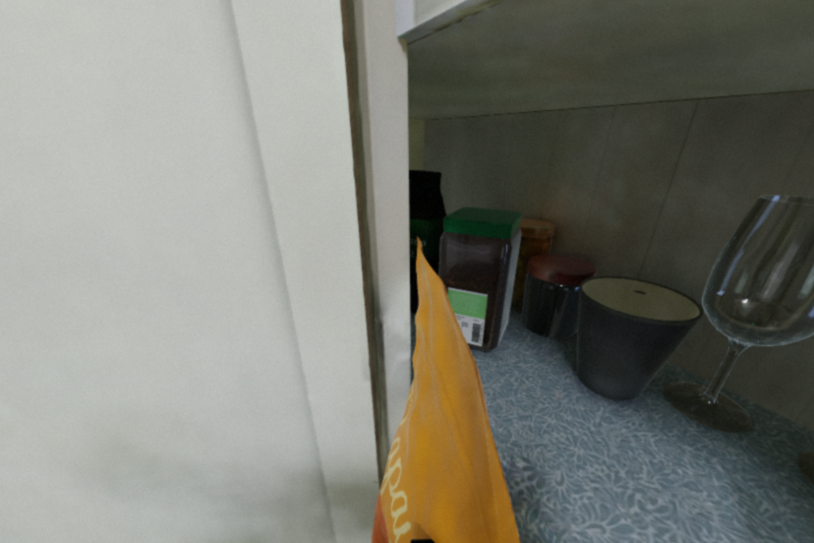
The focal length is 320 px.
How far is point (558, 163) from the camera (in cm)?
43.9
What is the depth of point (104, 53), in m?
0.134
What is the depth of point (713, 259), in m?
0.320
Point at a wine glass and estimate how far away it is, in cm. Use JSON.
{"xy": [756, 284], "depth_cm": 23.5}
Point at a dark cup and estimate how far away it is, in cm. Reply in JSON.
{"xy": [614, 330], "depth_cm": 27.4}
